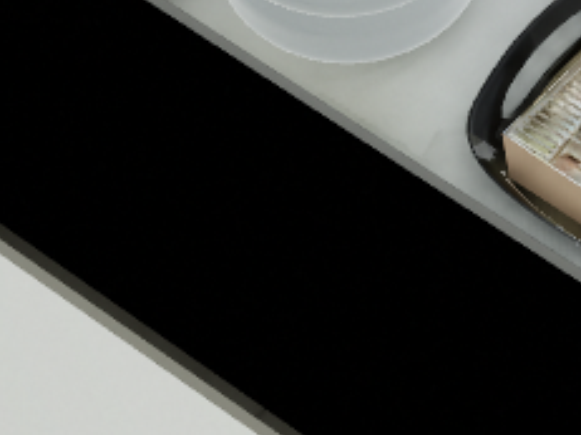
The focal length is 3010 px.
What is the distance between the spot at column 300, row 132 and the spot at column 106, row 69, measured point to point in metres?
Answer: The distance is about 0.31 meters.
What is the distance between the spot at column 252, row 277 and the spot at column 323, row 194, measured point to point in metres?
Answer: The distance is about 0.34 meters.
What is the distance between the spot at column 247, row 265 and the spot at column 66, row 232, measured point to point in metres?
Answer: The distance is about 0.41 meters.
If I'm looking through this camera, how far away is the spot at column 106, row 69 in metres?
Answer: It's 3.14 meters away.
Say which is nearer to the lens: the spot at column 300, row 132 or the spot at column 66, row 232.
Answer: I'd say the spot at column 300, row 132.
